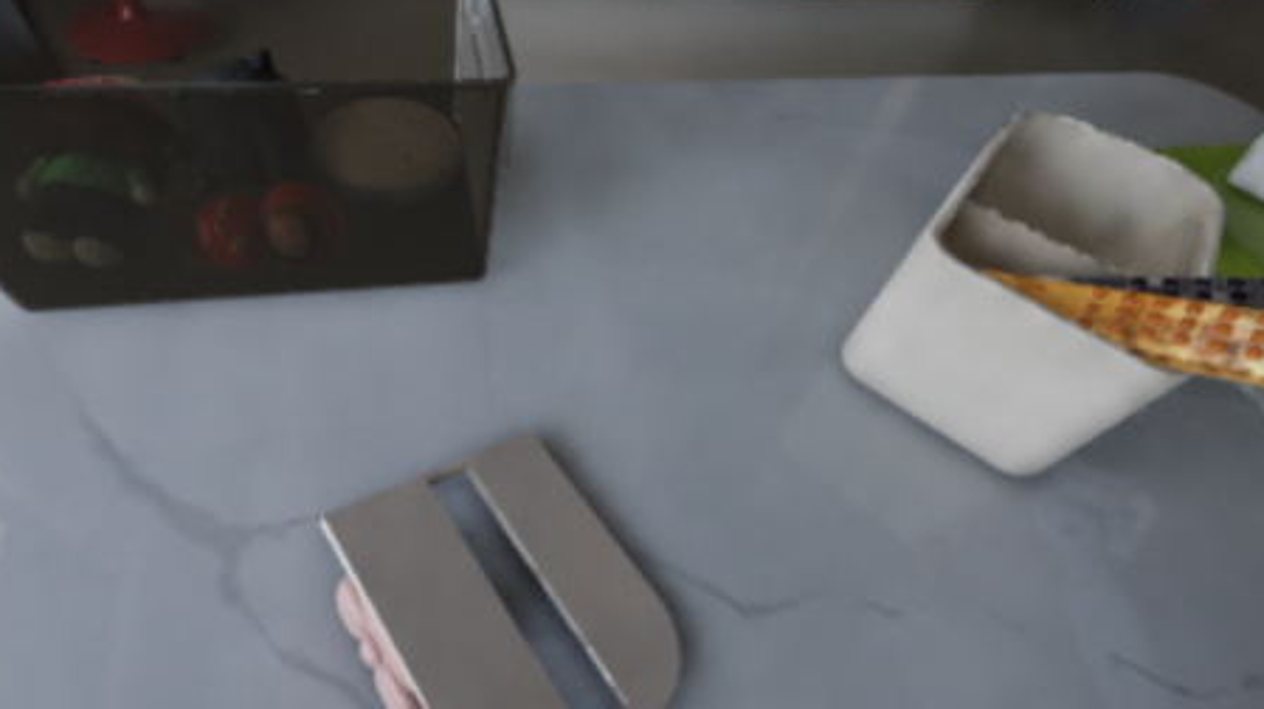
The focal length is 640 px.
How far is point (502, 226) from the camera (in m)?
0.440
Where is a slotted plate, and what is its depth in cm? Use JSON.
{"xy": [463, 671], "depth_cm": 24.4}
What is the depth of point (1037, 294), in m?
0.318
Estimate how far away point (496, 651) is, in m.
0.253
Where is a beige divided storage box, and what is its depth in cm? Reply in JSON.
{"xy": [1076, 206], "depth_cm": 44.3}
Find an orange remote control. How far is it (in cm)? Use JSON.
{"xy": [1209, 339], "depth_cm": 26.9}
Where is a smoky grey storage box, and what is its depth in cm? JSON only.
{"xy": [381, 139], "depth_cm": 29.9}
